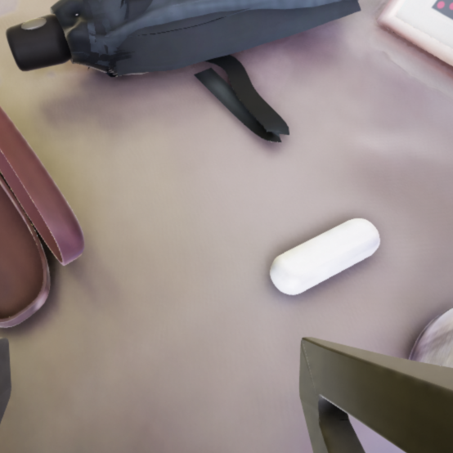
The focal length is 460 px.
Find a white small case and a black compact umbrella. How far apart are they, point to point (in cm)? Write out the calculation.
White small case: pixel (340, 243), depth ≈ 25.9 cm
Black compact umbrella: pixel (131, 19), depth ≈ 30.8 cm
Gap in the image plane ≈ 19.1 cm
Depth gap = 30.8 − 25.9 = 4.9 cm
Straight-line distance = √(gap in the image plane² + depth gap²) = √(19.1² + 4.9²) = 19.7 cm
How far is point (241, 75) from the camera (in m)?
0.349
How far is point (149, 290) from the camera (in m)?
0.263
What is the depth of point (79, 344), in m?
0.246
